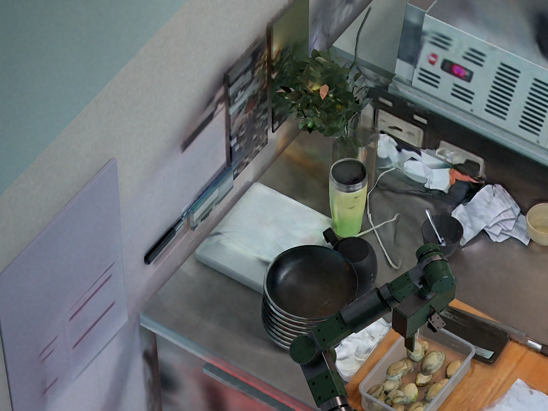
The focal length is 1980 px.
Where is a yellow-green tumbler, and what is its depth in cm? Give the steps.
Position in the image: (345, 195)
Edge pixels: (329, 197), (365, 197)
Apparent span = 365 - 329 = 36 px
True span ≈ 8.4 cm
Depth = focal length · true span / apparent span = 1980 · 8.4 / 36 = 462.0 cm
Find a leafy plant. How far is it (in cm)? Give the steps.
Position in the image: (326, 96)
Edge pixels: (315, 129), (340, 58)
Apparent span = √((340 - 315)² + (129 - 58)²) = 75 px
True span ≈ 18.3 cm
Depth = focal length · true span / apparent span = 1980 · 18.3 / 75 = 483.1 cm
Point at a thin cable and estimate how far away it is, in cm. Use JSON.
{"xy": [393, 266], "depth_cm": 460.9}
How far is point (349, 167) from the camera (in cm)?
456.9
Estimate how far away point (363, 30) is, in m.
4.850
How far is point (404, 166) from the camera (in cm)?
473.7
